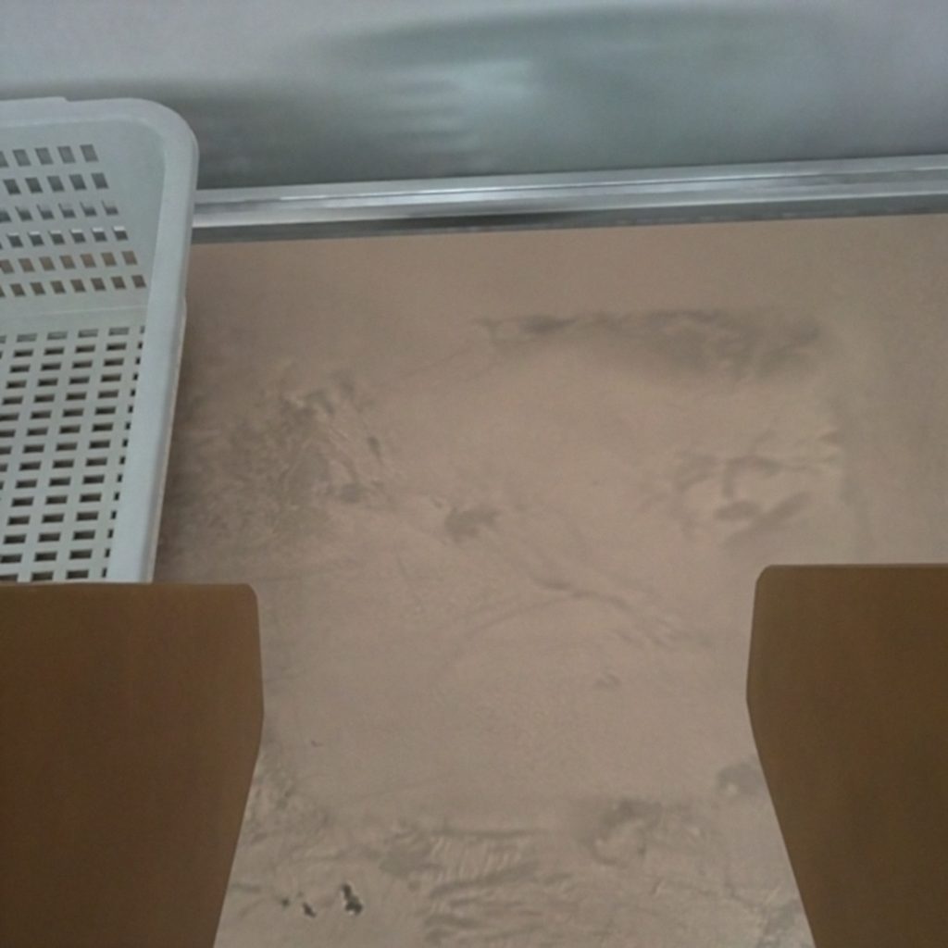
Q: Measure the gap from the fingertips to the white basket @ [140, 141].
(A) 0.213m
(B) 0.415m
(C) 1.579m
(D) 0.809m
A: B
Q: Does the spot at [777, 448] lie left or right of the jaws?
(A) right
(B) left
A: A
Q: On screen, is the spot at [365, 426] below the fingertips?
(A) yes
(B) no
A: B
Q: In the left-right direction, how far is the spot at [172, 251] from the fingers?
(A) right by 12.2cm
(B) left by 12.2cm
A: B
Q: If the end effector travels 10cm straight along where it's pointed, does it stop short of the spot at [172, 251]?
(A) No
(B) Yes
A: B
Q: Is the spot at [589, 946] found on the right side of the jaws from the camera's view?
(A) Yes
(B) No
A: A
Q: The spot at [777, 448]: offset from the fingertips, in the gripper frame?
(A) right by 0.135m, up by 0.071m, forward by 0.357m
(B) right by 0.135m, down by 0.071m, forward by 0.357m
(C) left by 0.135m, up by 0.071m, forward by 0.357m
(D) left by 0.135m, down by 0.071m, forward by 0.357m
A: B
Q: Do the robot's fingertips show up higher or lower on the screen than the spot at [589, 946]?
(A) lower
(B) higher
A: B
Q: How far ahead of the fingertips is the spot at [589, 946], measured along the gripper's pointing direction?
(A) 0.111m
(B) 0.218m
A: B
